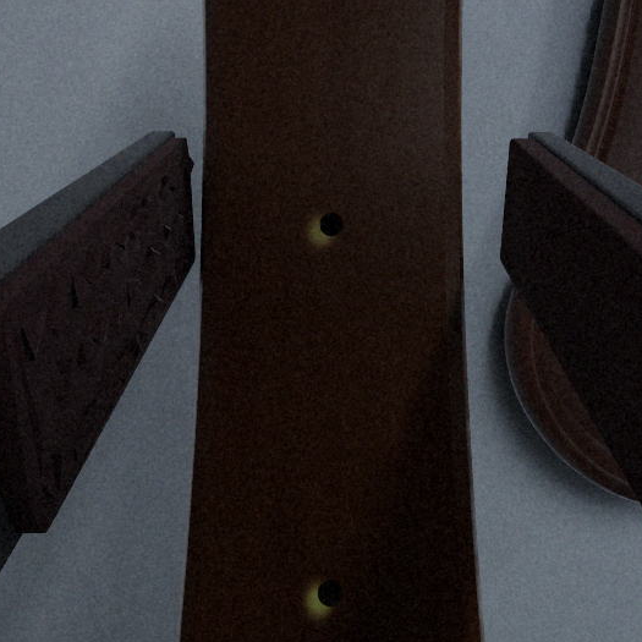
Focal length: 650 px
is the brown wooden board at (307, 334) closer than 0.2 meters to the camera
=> yes
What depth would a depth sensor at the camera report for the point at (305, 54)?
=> The camera is separated from the point at (305, 54) by 0.085 meters.
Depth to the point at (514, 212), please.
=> The distance from the camera to the point at (514, 212) is 0.090 meters.
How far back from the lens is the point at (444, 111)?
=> From the look of it, the point at (444, 111) is 0.085 meters from the camera.
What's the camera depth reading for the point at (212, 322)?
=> The depth of the point at (212, 322) is 0.089 meters.
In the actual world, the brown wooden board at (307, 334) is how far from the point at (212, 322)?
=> The real-world distance between the brown wooden board at (307, 334) and the point at (212, 322) is approximately 0.013 meters.
